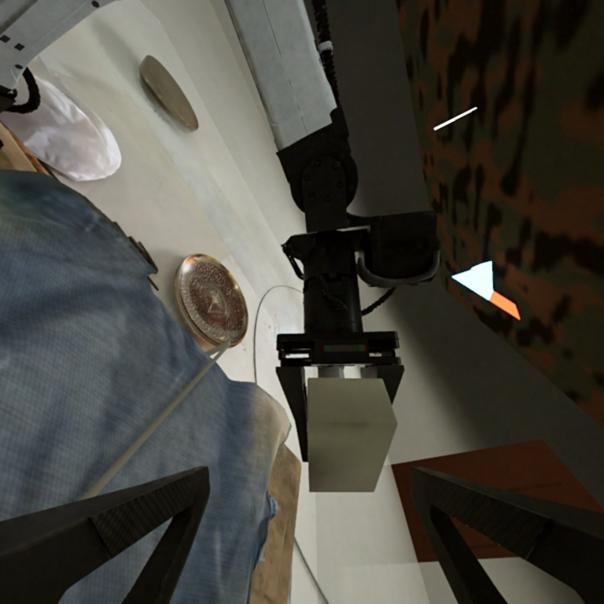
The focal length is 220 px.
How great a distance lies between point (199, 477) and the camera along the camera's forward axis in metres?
0.08

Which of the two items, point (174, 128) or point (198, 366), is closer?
point (198, 366)

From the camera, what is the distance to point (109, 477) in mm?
144

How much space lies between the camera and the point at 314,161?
0.17 metres

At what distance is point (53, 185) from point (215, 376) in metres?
0.25

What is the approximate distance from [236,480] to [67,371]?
0.20 metres

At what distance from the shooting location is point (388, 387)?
0.543 feet

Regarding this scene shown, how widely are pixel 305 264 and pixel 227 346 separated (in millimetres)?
195

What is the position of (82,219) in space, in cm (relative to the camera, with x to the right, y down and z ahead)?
(-21.2, -7.9, 20.8)

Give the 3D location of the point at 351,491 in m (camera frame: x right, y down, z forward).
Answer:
(0.040, 0.154, 0.175)

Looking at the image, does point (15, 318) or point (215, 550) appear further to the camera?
point (215, 550)

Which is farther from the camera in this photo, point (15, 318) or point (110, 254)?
point (110, 254)

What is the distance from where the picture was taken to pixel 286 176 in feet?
0.59

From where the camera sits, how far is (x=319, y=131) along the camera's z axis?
167mm

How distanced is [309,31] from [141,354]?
0.30 metres

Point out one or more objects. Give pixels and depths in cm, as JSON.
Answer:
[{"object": "grey rectangular block", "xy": [356, 437], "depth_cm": 13.0}]

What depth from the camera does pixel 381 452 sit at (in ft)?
0.46

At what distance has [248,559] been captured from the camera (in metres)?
0.21
